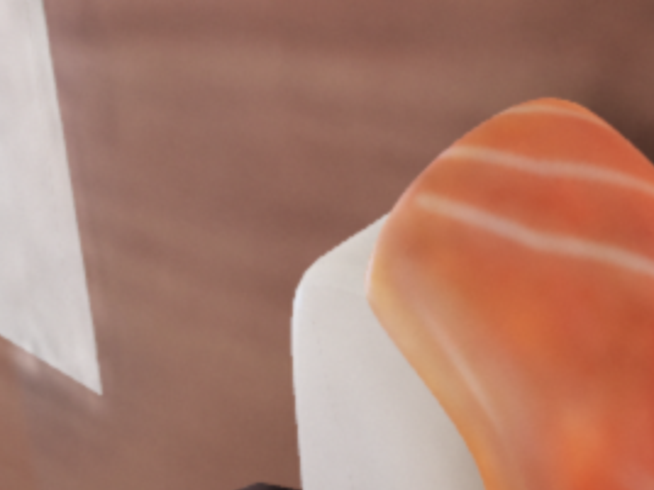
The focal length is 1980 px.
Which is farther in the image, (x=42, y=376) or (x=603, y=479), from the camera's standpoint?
(x=42, y=376)

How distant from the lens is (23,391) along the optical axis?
0.242 m

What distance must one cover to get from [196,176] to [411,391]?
75 millimetres

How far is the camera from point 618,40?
157mm

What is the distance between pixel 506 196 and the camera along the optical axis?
0.441 ft

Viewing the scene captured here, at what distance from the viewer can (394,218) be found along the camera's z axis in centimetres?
13.3

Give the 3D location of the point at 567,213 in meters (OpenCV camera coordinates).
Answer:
(0.017, -0.002, 0.135)

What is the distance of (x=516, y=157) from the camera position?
13.7 centimetres

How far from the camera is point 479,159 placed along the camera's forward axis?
0.136m

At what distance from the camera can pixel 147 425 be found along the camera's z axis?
0.737 ft

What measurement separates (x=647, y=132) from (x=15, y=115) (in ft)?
0.293

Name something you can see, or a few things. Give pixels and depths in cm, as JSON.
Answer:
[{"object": "salmon sushi", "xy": [560, 369], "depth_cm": 13.0}]

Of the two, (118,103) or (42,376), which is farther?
(42,376)

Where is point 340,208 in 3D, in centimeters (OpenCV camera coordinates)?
(0.1, -0.3, 18.9)

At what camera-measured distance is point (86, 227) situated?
0.221m
